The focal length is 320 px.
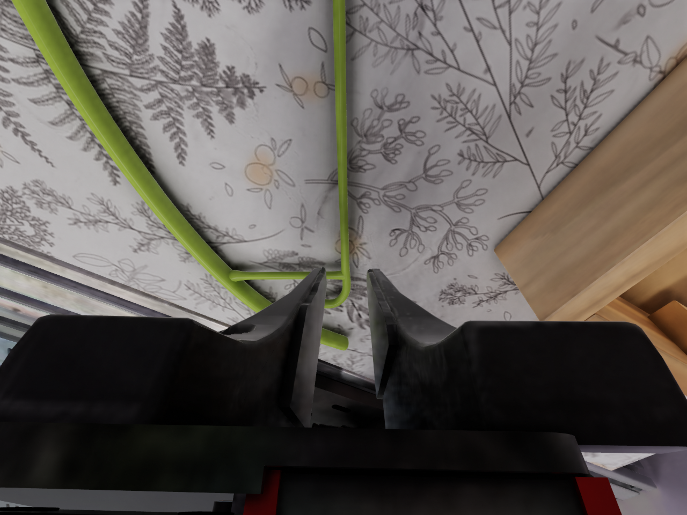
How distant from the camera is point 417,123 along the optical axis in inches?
5.51

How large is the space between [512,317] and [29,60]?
27.3 cm

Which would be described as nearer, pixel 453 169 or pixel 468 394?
pixel 468 394

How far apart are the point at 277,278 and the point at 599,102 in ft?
0.554

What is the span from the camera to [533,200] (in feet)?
0.522

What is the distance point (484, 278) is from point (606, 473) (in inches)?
12.19

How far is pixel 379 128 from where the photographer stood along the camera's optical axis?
0.141m

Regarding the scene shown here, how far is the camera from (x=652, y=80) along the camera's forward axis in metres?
0.129

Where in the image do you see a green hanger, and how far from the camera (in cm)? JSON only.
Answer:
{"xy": [95, 111], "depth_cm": 13.0}

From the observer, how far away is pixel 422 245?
0.576ft

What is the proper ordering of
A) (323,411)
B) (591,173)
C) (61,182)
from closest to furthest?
(591,173), (61,182), (323,411)

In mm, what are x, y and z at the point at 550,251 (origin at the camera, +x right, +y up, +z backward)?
(91, 3, -140)

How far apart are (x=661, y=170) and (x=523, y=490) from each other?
0.455ft

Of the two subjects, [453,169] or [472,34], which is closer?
[472,34]

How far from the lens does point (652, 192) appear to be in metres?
0.113

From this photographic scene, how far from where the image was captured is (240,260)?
0.604 ft

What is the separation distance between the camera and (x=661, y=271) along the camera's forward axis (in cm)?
17.1

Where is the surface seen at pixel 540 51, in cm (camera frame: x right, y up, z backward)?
(7.6, 7.9, -12.4)
